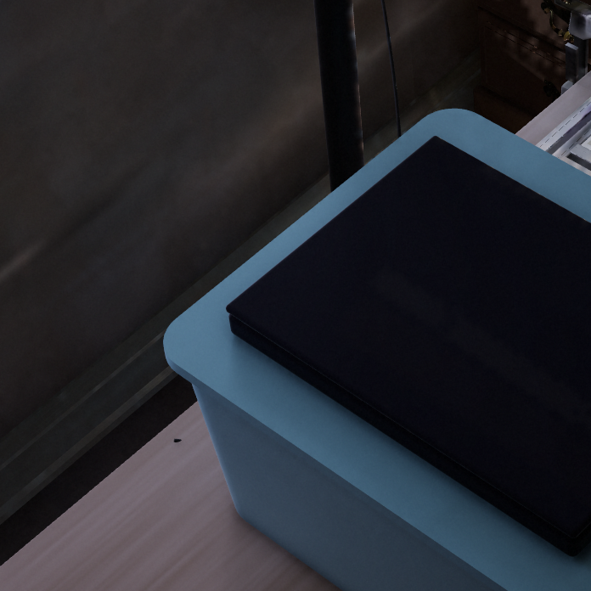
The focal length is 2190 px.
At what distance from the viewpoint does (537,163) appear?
1.90 meters

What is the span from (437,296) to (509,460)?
0.583 ft

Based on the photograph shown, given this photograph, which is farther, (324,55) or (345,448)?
(324,55)

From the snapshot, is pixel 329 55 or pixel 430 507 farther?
pixel 329 55

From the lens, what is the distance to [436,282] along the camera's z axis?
5.812 ft

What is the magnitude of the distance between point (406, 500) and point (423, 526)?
28 mm

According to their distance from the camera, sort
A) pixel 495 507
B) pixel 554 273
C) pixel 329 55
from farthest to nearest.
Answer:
1. pixel 329 55
2. pixel 554 273
3. pixel 495 507

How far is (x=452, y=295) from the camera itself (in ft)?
5.77

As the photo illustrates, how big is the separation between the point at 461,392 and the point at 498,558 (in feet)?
0.46

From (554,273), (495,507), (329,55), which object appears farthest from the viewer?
(329,55)

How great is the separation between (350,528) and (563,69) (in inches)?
55.14

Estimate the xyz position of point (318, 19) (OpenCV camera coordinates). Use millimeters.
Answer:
(21, -249, 1974)

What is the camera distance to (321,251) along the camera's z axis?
180.6 cm

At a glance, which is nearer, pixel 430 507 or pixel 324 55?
pixel 430 507

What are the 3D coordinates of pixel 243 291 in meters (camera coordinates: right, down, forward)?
(-0.043, -0.003, 1.829)

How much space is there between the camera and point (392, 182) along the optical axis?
1.85m

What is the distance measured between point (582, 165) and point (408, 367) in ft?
1.75

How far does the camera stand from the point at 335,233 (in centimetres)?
181.9

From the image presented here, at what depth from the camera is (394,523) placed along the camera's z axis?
5.565 ft

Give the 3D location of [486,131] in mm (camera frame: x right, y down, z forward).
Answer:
(169, -145, 1937)

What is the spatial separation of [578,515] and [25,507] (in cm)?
145.1

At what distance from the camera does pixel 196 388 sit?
5.940 feet

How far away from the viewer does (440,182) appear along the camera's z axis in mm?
1849
